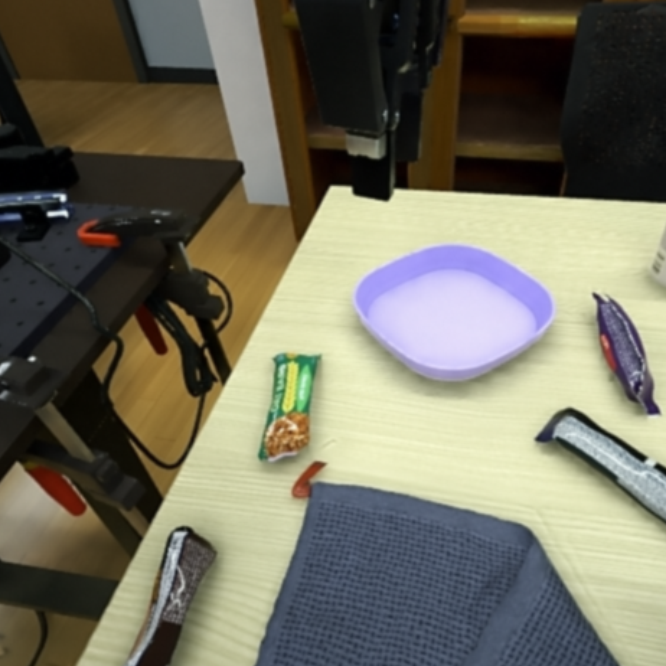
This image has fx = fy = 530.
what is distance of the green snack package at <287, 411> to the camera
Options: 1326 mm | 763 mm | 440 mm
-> 440 mm
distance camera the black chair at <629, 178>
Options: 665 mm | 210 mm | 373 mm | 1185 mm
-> 1185 mm
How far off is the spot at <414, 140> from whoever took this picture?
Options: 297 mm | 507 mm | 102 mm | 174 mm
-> 297 mm
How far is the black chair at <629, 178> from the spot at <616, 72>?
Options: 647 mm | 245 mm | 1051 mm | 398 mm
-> 245 mm
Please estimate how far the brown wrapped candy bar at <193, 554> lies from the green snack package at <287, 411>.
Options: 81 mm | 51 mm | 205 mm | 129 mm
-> 129 mm
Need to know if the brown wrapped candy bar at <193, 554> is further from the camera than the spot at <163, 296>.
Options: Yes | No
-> No
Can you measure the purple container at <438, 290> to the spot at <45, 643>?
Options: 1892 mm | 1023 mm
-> 1023 mm
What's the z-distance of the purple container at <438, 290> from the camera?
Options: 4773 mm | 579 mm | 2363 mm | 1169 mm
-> 579 mm
